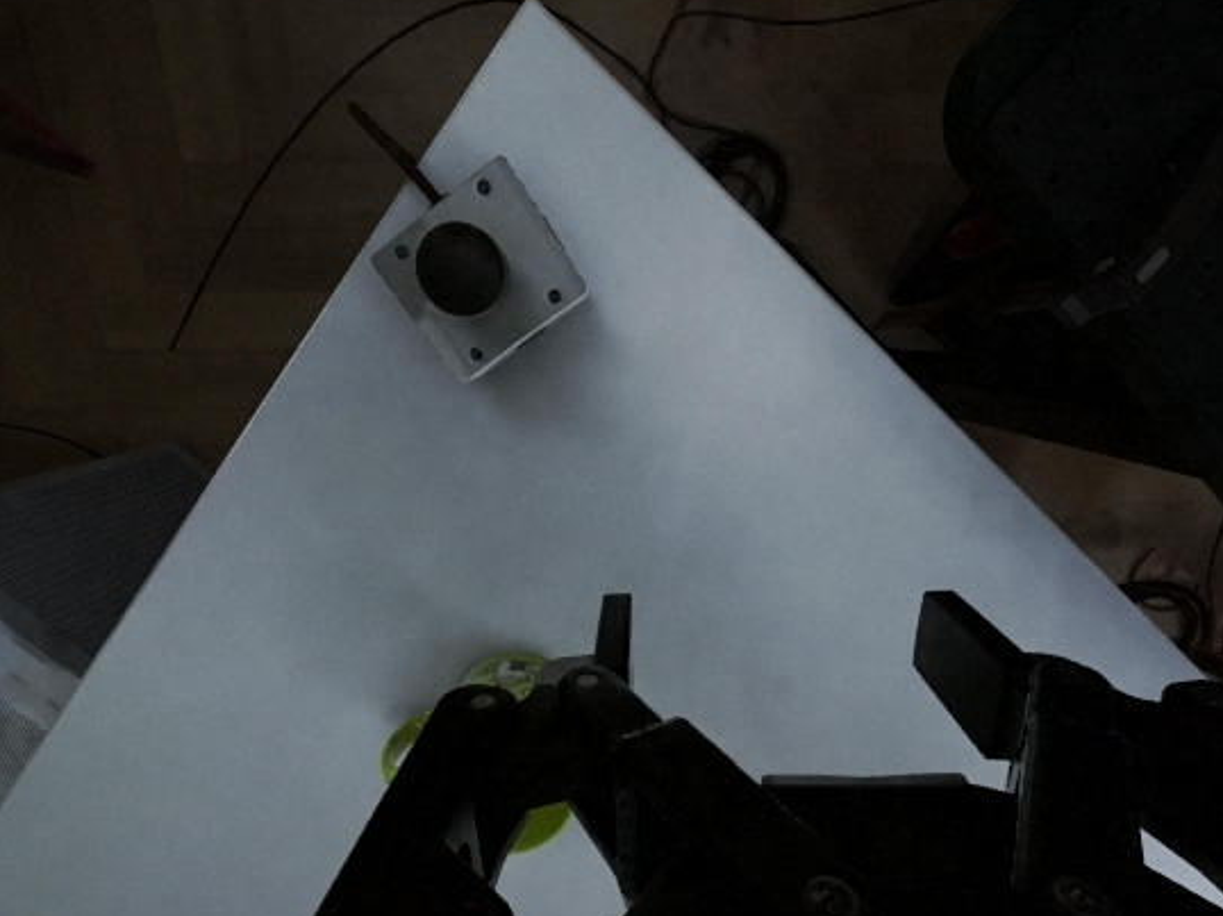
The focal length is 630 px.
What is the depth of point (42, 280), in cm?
100.2
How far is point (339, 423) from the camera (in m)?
0.378
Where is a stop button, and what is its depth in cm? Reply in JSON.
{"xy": [505, 269], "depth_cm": 26.7}
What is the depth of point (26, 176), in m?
0.955
